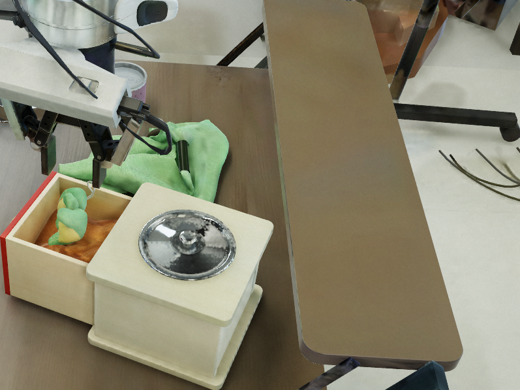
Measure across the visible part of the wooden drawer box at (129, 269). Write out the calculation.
True size ~ 18.2 cm
Opposite edges: (100, 348), (160, 186)
Size in the image = sqrt((160 - 100)**2 + (348 - 186)**2) = 173 px
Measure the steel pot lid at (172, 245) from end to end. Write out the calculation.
True size ~ 9.9 cm
Opposite edges: (138, 245), (236, 245)
Size in the image = 236 - 138 = 98 px
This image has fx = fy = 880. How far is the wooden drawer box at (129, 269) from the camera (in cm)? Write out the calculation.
Distance from the camera = focal length * true size / size in the image = 880 * 18.2 / 173 = 92.6 cm
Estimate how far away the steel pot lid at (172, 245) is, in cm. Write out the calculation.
Distance from the camera = focal length * true size / size in the image = 880 * 9.9 / 98 = 88.9 cm
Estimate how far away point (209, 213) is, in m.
0.924
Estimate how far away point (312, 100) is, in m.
1.062
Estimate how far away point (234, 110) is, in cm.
124.6
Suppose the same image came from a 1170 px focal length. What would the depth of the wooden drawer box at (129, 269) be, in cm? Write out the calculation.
Distance from the camera = focal length * true size / size in the image = 1170 * 18.2 / 173 = 123.1 cm
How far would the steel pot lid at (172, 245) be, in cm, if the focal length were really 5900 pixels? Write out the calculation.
Distance from the camera = focal length * true size / size in the image = 5900 * 9.9 / 98 = 596.0 cm
